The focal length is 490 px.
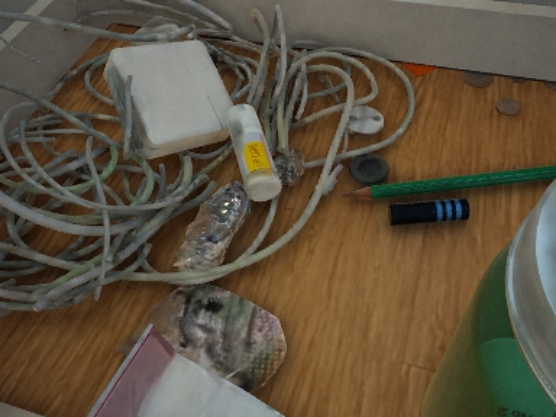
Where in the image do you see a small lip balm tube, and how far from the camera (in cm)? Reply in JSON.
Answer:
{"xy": [246, 135], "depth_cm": 32.9}

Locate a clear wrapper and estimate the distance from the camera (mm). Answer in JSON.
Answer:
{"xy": [201, 232], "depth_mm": 298}

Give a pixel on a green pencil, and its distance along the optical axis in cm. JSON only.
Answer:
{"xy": [381, 193], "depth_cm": 32.6}

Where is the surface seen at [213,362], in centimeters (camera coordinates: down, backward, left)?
(8.3, -26.8, 3.4)

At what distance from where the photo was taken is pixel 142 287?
0.309 meters

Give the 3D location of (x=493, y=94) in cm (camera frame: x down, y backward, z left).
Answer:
(-9.0, -38.5, -17.1)

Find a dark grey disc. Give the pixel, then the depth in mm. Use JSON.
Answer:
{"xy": [372, 170], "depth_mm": 344}

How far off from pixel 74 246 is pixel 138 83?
113 millimetres

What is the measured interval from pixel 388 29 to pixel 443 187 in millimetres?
151

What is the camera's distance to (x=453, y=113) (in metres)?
0.376

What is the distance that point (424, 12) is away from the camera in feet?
1.233

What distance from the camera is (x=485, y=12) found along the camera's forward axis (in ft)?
1.181

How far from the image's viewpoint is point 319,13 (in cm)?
40.7

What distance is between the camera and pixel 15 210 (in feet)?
0.830

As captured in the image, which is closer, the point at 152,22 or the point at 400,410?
the point at 400,410

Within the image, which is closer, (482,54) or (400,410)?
(400,410)

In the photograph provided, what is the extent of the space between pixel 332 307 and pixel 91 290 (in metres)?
0.134

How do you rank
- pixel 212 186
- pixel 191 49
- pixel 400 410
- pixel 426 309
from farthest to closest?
pixel 191 49
pixel 212 186
pixel 426 309
pixel 400 410

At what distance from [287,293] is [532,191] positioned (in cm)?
17.9

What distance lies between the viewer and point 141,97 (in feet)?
1.072

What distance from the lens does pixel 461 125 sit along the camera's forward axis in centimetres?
36.8

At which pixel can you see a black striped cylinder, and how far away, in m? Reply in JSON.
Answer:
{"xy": [410, 215], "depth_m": 0.307}
